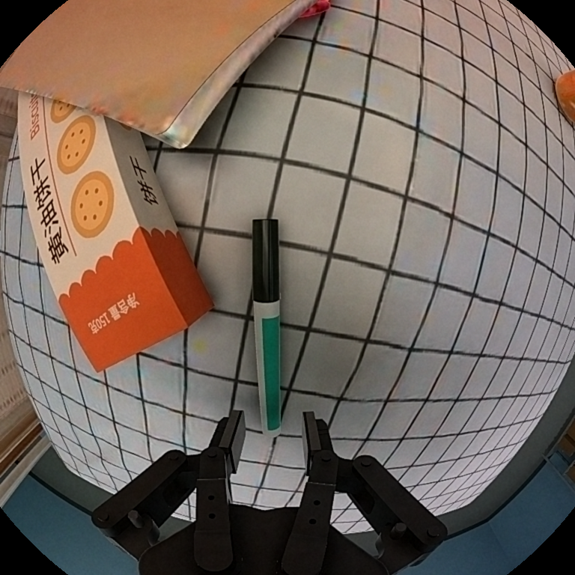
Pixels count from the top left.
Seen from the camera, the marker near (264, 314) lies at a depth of 5 inches.
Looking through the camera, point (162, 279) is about 4 inches away.
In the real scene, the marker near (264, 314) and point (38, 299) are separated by 8 inches, point to point.
